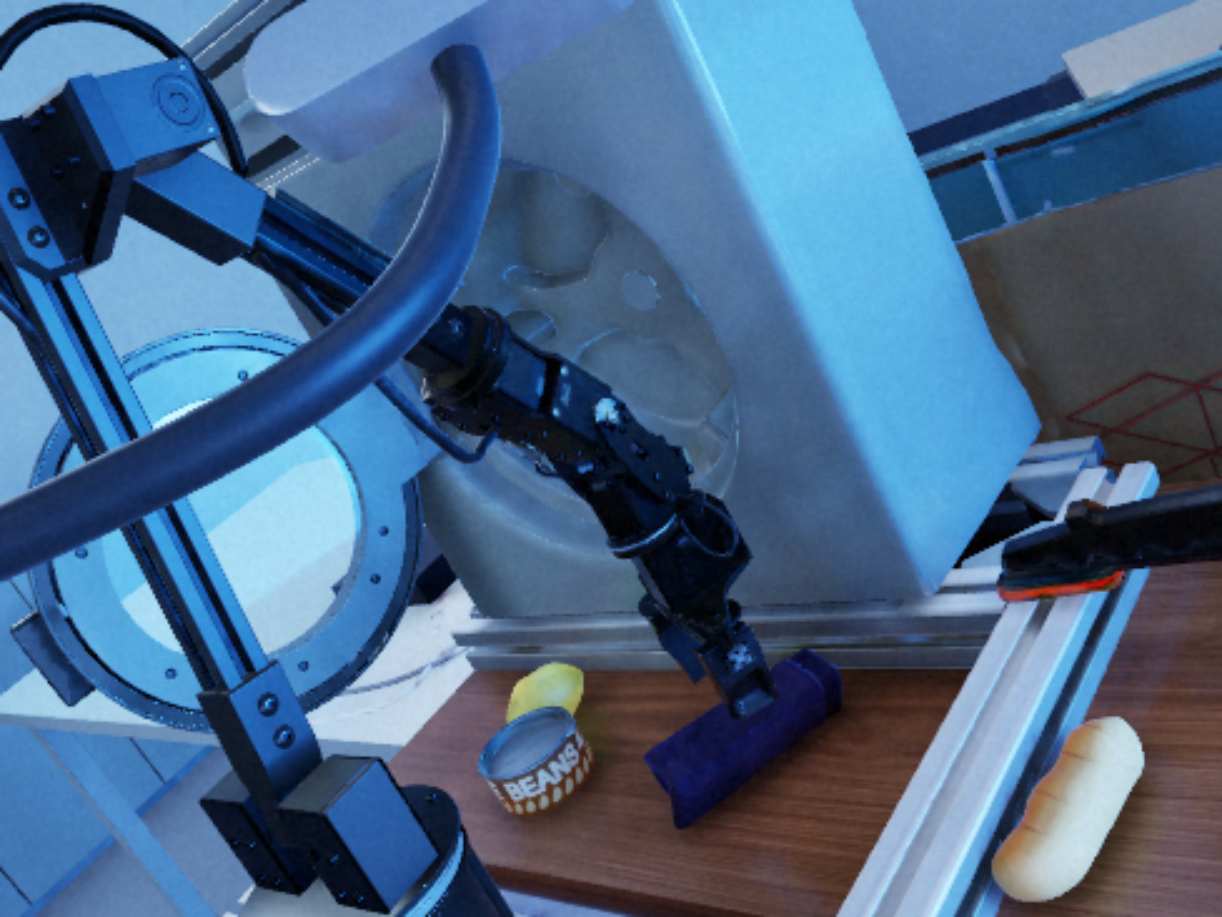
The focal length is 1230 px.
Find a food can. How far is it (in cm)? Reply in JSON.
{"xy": [524, 803], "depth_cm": 73.2}
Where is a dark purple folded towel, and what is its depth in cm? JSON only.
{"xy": [737, 747], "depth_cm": 64.1}
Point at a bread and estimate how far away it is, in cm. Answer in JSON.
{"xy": [1055, 858], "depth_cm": 47.7}
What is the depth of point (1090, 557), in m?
0.582
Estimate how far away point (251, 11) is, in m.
0.724
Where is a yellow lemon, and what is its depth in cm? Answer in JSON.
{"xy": [567, 680], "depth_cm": 80.3}
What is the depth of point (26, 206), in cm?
41.0
